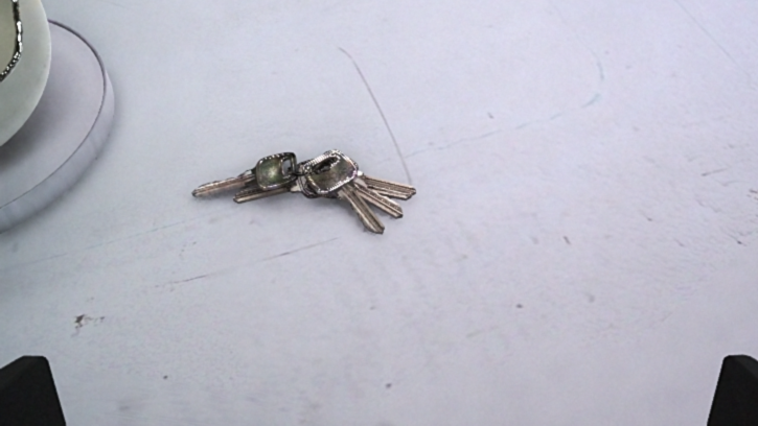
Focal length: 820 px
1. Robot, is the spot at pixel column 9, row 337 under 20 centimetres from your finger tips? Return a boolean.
false
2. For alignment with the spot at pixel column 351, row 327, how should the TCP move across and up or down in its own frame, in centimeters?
left 1.9 centimetres; down 15.5 centimetres
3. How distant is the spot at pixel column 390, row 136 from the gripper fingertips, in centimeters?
around 32.5 centimetres
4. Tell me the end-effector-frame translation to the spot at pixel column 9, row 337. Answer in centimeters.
left 16.7 centimetres; down 15.8 centimetres; forward 19.3 centimetres
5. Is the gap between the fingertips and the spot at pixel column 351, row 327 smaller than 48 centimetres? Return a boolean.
true
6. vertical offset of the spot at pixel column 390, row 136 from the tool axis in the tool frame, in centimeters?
down 11.7 centimetres
